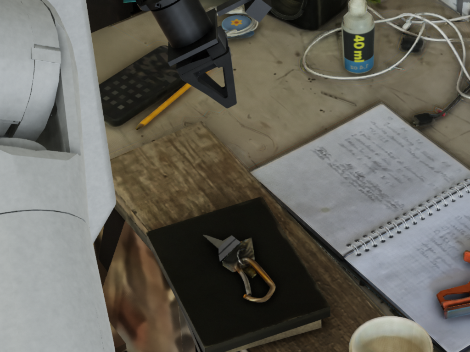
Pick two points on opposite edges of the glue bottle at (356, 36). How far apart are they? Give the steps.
Actual size ~ 4.4 cm
Opposite edges: (342, 36), (374, 36)
Size in the image = 374 - 342 = 32 px
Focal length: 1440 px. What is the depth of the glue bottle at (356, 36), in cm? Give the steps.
Depth = focal length * actual size / size in the image = 1440 * 4.4 / 32 = 198.0 cm
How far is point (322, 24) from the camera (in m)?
2.084
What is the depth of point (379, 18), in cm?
209.4
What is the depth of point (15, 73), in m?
0.975
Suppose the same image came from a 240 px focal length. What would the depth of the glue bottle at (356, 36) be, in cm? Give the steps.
Depth = focal length * actual size / size in the image = 240 * 4.4 / 32 = 33.0 cm
